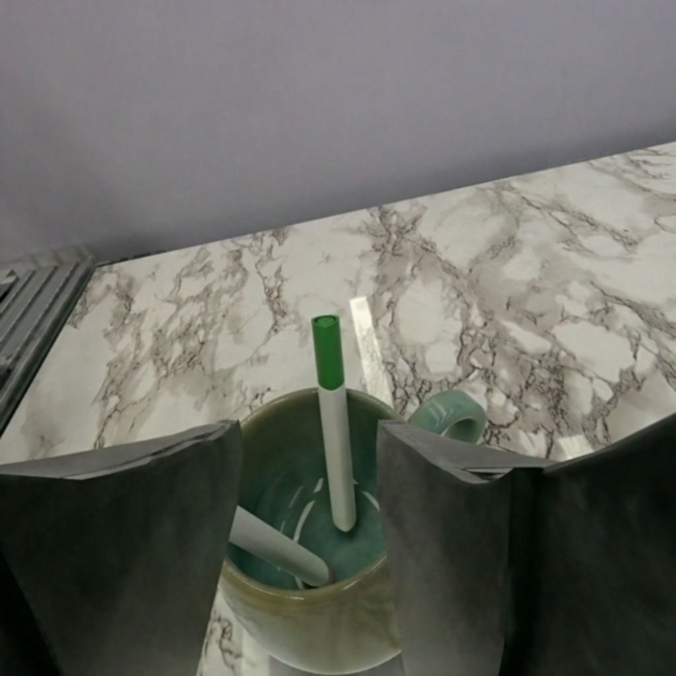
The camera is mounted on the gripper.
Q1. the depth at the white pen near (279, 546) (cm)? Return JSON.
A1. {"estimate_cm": 18.2}

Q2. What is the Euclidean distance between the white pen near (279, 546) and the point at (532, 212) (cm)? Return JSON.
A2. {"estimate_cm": 39.6}

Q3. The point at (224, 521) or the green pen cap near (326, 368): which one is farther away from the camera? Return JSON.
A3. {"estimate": "green pen cap near (326, 368)"}

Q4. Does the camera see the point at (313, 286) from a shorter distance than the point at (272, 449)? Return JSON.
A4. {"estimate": false}

